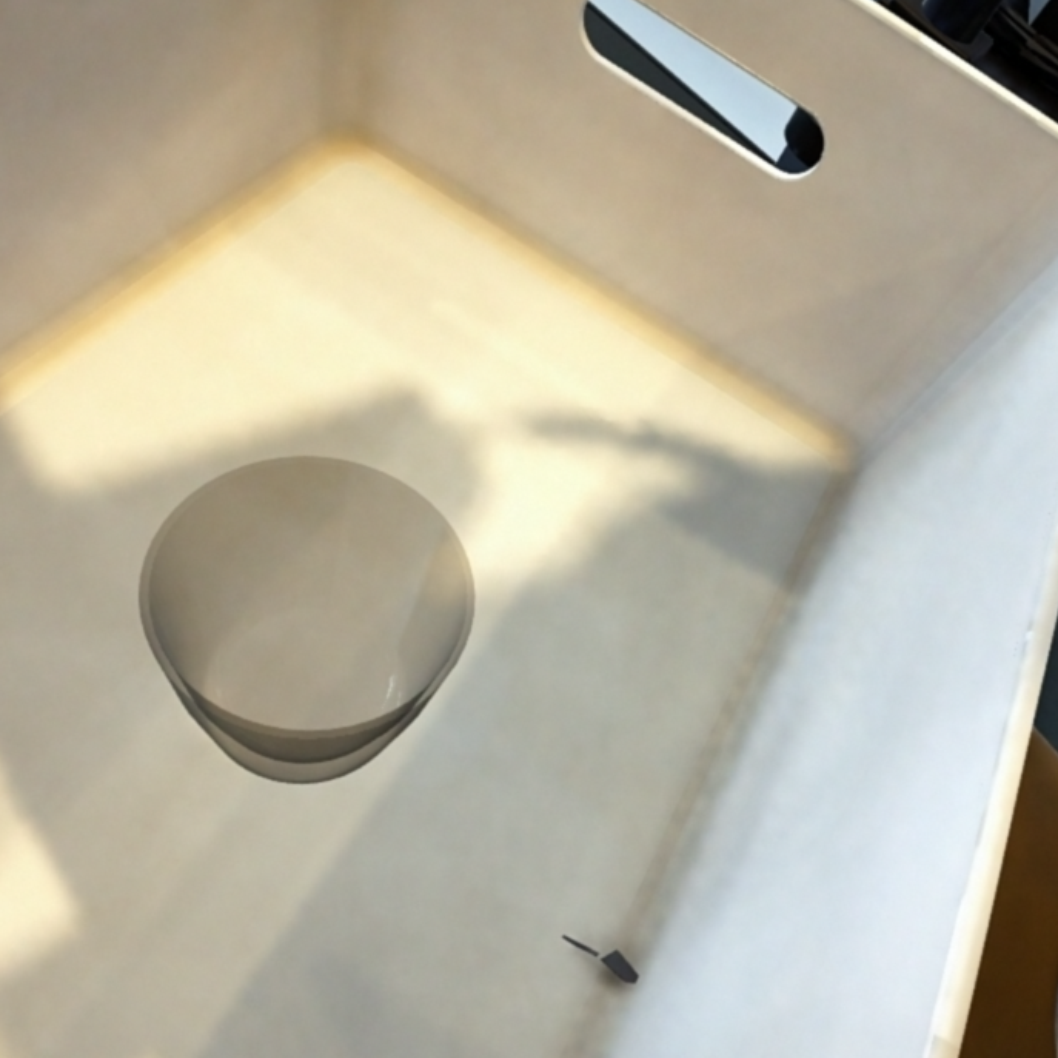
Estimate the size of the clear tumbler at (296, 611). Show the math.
Physical span ~ 7.9 cm
Endpoints: (191, 717), (417, 491)
Apparent span = sqrt((417 - 191)**2 + (717 - 491)**2) = 320 px
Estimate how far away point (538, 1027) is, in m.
0.265
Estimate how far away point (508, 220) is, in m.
0.401
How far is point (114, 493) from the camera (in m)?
0.297
